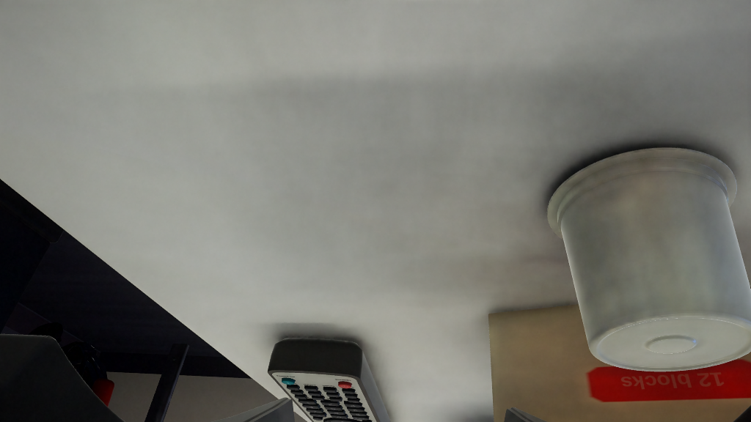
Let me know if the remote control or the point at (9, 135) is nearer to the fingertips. The remote control.
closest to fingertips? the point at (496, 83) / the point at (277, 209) The point at (277, 209).
